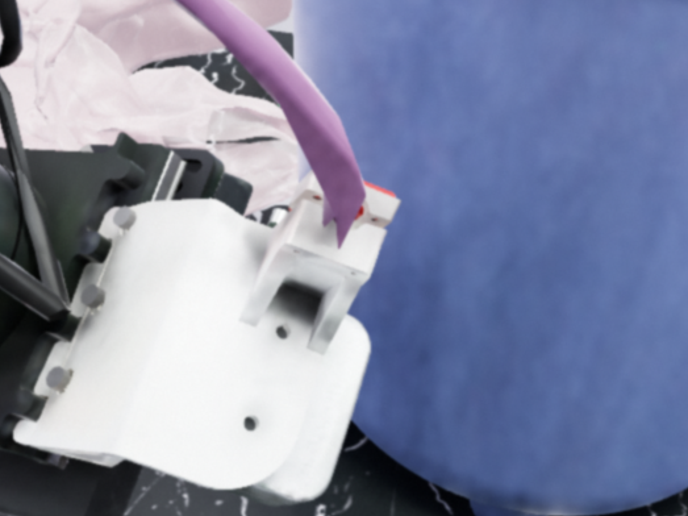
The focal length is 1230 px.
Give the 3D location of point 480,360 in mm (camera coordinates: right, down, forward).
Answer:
(45, 33, 403)

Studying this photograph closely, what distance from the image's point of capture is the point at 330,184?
8.71 inches

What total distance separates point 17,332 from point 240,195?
65 mm

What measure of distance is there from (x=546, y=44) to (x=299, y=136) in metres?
0.12

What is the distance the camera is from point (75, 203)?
0.993 feet

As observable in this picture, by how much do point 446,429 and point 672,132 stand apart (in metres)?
0.15

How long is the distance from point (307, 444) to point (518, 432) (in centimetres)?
17.6

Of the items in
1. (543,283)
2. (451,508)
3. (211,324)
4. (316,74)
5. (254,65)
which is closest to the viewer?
(254,65)

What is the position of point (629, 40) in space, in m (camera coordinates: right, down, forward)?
(0.072, -0.055, 0.308)

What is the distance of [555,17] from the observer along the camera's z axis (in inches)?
12.21

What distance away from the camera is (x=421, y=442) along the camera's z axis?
44.7 cm

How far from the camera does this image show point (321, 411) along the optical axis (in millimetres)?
262

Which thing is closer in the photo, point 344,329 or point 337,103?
point 344,329

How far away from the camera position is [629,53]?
310 millimetres

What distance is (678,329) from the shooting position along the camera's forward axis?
1.247 ft

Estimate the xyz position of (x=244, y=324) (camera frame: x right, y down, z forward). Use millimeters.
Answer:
(-21, 14, 255)

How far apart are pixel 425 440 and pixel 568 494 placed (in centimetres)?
5.5

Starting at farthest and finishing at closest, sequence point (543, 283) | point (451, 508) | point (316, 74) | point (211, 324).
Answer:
1. point (451, 508)
2. point (316, 74)
3. point (543, 283)
4. point (211, 324)

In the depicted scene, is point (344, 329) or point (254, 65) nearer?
point (254, 65)

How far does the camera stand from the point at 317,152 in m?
0.21

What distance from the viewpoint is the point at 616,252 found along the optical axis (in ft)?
1.17

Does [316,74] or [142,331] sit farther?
[316,74]

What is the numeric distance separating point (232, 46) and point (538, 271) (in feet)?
0.62
